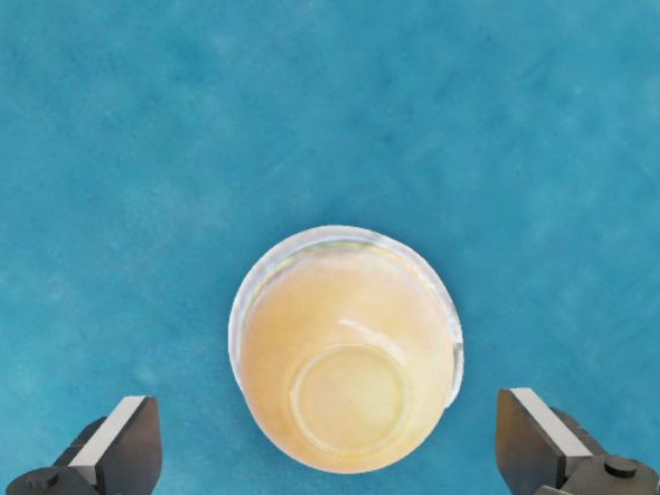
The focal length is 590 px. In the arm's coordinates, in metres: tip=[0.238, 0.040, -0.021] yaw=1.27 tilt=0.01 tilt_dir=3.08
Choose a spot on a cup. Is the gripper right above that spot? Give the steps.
Cup: at (344, 329)
Spot straight below the gripper: (326, 392)
Error right in the image ≈ 0.006 m
Error up in the image ≈ 0.019 m
Image right, in the arm's axes = (cos(yaw), sin(yaw)) = (cos(1.27), sin(1.27)) = (0.296, 0.955)
Image up, in the arm's axes = (-sin(yaw), cos(yaw)) = (-0.955, 0.296)
Move = error right × image right + error up × image up = 0.006 × (0.296, 0.955) + 0.019 × (-0.955, 0.296) = (-0.016, 0.011) m
New position = tip + move = (0.238, 0.040) + (-0.016, 0.011) = (0.222, 0.051) m
Length of the move = √((-0.016)² + 0.011²) = 0.019 m
Lined up (within 0.02 m)? 0.019 < 0.02, so yes
